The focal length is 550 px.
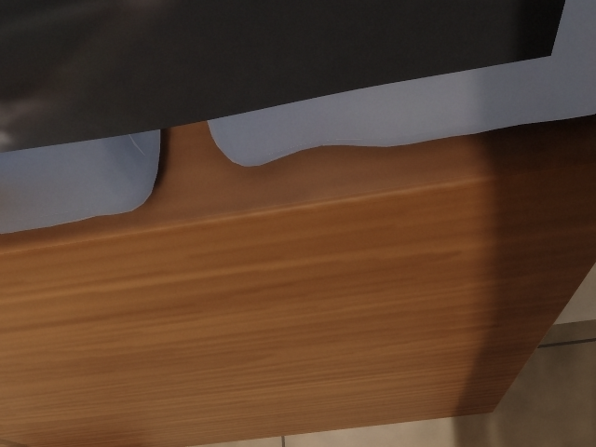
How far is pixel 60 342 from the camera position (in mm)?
374

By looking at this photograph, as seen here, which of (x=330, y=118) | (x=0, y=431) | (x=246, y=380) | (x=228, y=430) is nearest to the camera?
(x=330, y=118)

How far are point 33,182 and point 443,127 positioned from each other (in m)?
0.177

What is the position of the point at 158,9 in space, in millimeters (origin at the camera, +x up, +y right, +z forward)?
(50, -33, 130)

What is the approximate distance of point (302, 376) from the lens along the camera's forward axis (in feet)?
1.619

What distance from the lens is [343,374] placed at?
0.499 meters

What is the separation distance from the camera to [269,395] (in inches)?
21.34

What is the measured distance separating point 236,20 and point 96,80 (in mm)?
41

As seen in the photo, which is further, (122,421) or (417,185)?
(122,421)

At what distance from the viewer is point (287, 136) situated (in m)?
0.243

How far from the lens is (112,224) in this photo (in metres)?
0.266

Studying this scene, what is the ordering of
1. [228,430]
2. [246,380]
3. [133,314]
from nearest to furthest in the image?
1. [133,314]
2. [246,380]
3. [228,430]

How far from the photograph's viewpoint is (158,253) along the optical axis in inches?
10.97

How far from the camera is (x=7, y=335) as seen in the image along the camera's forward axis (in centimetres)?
35.7

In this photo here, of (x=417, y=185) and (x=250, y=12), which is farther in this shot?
(x=417, y=185)

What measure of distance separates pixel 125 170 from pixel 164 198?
33 mm

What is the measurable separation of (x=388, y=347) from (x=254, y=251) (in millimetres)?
202

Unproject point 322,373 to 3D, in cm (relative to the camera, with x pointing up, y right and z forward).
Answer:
(-13.4, 2.2, 49.1)

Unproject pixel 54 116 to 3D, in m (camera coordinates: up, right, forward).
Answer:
(0.030, -0.069, 0.155)

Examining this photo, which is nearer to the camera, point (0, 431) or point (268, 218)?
point (268, 218)

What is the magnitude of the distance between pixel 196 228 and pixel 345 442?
552 mm

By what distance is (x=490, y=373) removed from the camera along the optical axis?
536 millimetres

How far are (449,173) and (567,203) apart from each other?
6.6cm
